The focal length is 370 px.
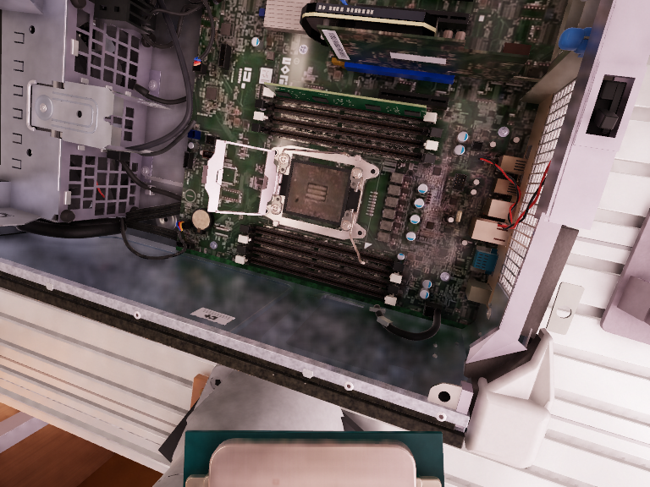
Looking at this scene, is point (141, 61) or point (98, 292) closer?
point (98, 292)

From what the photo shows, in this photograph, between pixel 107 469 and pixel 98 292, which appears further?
pixel 107 469

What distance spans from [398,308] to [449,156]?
0.140 metres

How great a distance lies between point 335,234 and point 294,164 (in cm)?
7.5

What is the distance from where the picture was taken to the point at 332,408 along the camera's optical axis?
365 mm

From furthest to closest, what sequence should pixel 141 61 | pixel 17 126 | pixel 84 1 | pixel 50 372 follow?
pixel 50 372, pixel 141 61, pixel 17 126, pixel 84 1

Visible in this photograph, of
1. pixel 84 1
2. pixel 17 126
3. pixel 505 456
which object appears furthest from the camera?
pixel 17 126

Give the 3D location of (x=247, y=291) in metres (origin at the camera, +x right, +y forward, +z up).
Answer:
(-0.067, 0.323, -0.041)

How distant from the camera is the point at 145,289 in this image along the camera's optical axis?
0.286 metres

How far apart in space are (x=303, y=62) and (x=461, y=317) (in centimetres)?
26.5

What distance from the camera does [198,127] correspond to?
1.211 feet

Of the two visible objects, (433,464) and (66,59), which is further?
(66,59)

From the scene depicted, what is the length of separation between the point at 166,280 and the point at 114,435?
31.8 centimetres

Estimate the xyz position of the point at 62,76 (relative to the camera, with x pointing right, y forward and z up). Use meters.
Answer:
(-0.213, 0.302, 0.135)

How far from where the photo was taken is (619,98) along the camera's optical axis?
15.2 cm

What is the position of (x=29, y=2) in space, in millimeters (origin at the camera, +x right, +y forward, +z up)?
(-215, 272, 176)

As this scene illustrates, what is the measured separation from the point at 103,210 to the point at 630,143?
47.9cm

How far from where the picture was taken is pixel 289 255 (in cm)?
35.6

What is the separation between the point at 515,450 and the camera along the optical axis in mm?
179

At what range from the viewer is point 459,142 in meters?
0.307

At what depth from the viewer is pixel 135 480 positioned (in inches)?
53.29

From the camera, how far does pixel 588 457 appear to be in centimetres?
33.4

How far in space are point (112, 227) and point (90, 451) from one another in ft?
4.452
